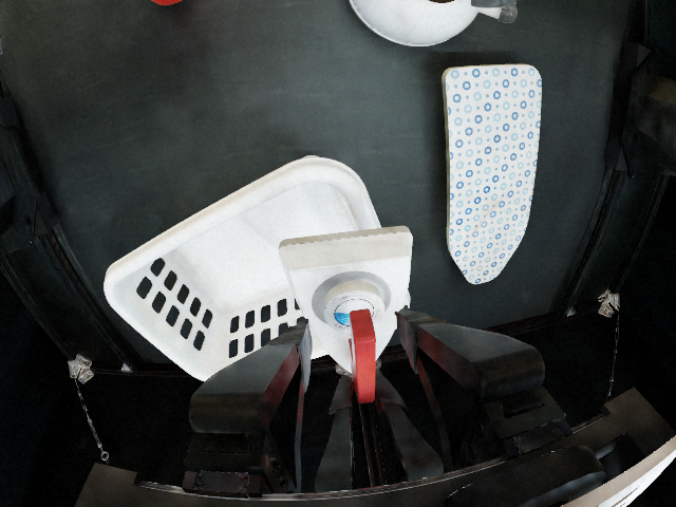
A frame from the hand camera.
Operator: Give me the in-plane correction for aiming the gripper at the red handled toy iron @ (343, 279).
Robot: Just 0.2 centimeters left and 0.9 centimeters up.
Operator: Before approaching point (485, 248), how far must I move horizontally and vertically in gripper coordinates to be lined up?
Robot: It's 18.8 centimeters right and 4.4 centimeters down.
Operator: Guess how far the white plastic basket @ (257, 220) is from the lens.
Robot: Estimated at 34.4 centimeters.
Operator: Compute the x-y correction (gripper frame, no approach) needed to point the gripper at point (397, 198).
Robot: You'd go 7.4 centimeters right and 1.3 centimeters up.
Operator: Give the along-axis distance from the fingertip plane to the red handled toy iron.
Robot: 2.9 centimeters along the approach axis.
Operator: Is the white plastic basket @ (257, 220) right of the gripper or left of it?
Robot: Looks like left.
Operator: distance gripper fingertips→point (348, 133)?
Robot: approx 21.7 centimeters
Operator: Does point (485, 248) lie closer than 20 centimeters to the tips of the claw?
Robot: Nope.
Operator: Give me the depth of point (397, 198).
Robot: Its depth is about 35.1 centimeters.
